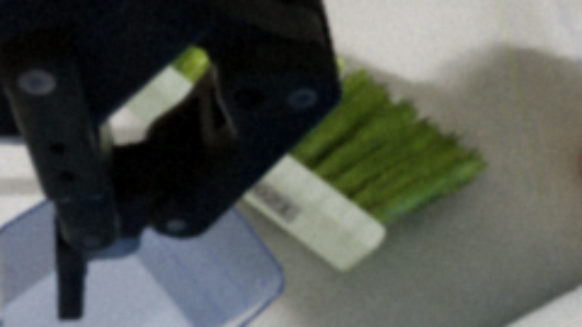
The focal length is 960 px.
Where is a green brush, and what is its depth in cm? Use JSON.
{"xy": [413, 168], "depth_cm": 35.6}
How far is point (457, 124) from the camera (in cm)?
41.0
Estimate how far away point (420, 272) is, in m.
0.381
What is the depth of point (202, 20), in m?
0.161
